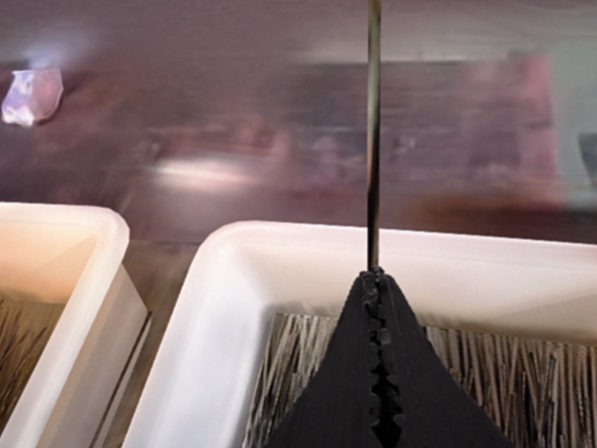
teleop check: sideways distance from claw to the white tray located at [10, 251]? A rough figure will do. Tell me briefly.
Just about 0.30 meters left.

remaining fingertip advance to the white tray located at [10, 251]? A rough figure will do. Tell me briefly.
I'd say 0.24 meters.

